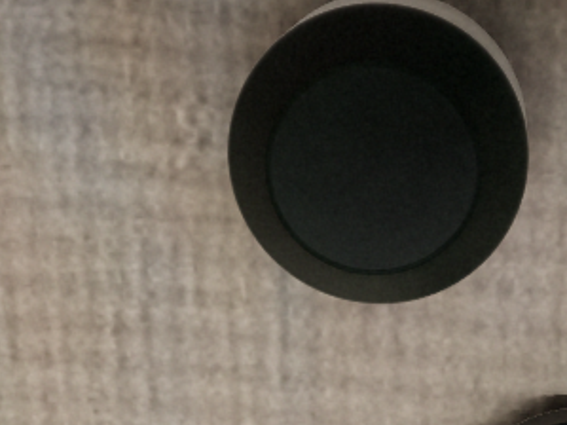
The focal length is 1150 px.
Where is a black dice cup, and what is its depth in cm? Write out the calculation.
Pixel: (402, 198)
Edge pixels: (228, 147), (528, 147)
Size in pixels = 528 - 228 = 300 px
True size ~ 6.9 cm
Distance from the camera = focal length * true size / size in pixels = 1150 * 6.9 / 300 = 26.4 cm
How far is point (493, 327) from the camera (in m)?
0.332
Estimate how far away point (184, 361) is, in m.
0.334
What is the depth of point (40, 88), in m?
0.313
